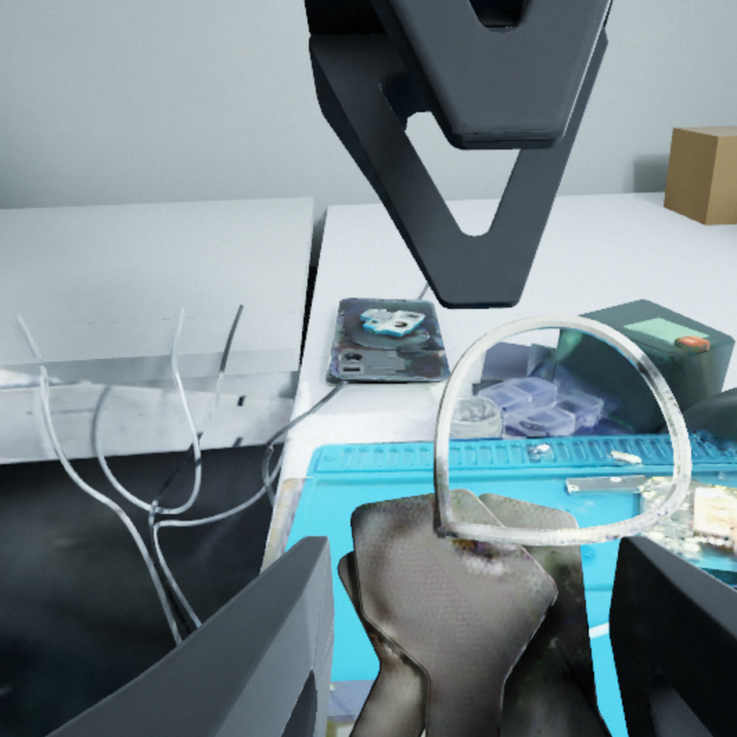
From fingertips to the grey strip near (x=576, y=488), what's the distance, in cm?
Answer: 19.2
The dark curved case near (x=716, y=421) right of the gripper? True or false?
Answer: true
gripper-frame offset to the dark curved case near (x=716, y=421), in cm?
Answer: right 12.0; down 8.7; forward 19.9
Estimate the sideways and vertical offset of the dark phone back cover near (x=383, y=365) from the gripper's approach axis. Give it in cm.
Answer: left 3.1; down 12.5
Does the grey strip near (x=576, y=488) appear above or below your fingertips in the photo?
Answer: above
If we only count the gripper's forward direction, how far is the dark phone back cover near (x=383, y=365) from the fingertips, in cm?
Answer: 34.5
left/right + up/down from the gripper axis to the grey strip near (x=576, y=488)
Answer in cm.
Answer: right 5.3; down 9.3
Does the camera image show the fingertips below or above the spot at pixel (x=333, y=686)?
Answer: above
